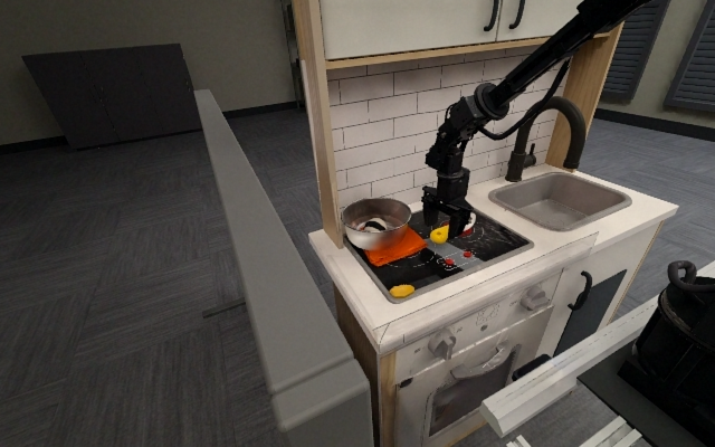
Operator: For the log: distance between pixel <486, 260> and the orange cloth located at <383, 257>? A rough figure will do.
Robot: A string stretched from pixel <486, 260> to the orange cloth located at <383, 257> would measure 16 cm.
Operator: How far are the oven knob located at <537, 295> and pixel <254, 304> from each other? A rough figure will do.
Robot: A straight line from the oven knob located at <537, 295> to pixel <254, 304> would be 47 cm long.
Operator: Which is nearest the camera out of the silver metal container located at <359, 210> and pixel <474, 155>?
Robot: Between the silver metal container located at <359, 210> and pixel <474, 155>, the one more in the foreground is the silver metal container located at <359, 210>.
Operator: Where along the depth axis is the orange cloth located at <383, 257>, counting from the camera? A rough figure will do.
Robot: The orange cloth located at <383, 257> is at a depth of 51 cm.
Operator: At what distance from the camera does pixel <303, 440> appear? A rough figure will do.
Robot: The distance from the camera to pixel <303, 440> is 14 cm.
Operator: Which is the far one, pixel <67, 378> or the oven knob located at <537, 295>?
Robot: In terms of distance to the camera, between pixel <67, 378> and the oven knob located at <537, 295> the larger belongs to pixel <67, 378>.
Operator: Between pixel <486, 260> and pixel <99, 296>, which is at greater depth?
Robot: Of pixel <486, 260> and pixel <99, 296>, the camera is farther from pixel <99, 296>.
